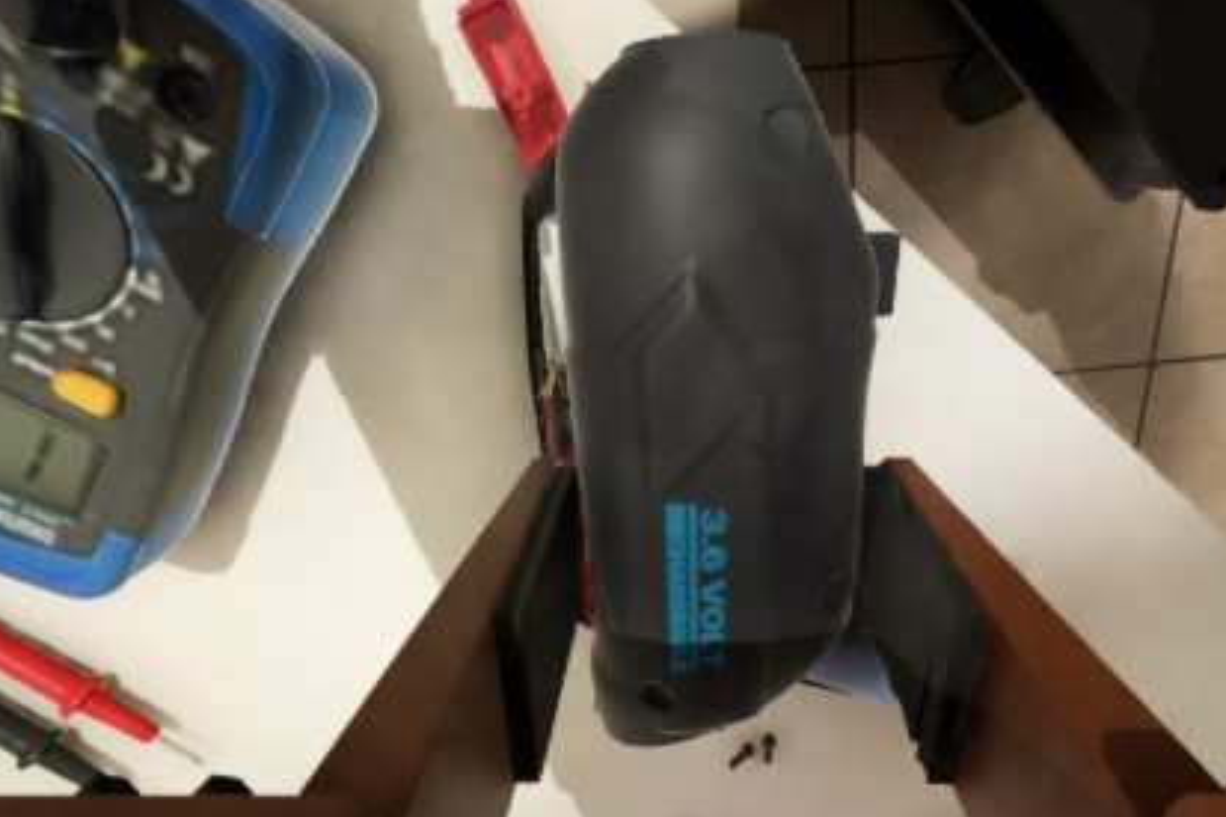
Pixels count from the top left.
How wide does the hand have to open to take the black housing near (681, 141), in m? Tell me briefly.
In reality, the black housing near (681, 141) is 0.041 m wide.
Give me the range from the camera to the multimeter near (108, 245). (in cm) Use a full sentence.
The distance between the lens and the multimeter near (108, 245) is 11.6 cm.
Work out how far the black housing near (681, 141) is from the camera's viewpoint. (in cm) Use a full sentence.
In camera coordinates, the black housing near (681, 141) has a depth of 6.9 cm.
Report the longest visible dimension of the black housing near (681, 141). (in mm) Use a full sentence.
From one end to the other, the black housing near (681, 141) is roughly 96 mm.
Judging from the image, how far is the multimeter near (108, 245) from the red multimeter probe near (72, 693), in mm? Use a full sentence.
A straight line from the multimeter near (108, 245) to the red multimeter probe near (72, 693) would be 156 mm long.
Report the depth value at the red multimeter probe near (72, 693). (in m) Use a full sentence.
The z-distance from the camera to the red multimeter probe near (72, 693) is 0.183 m.
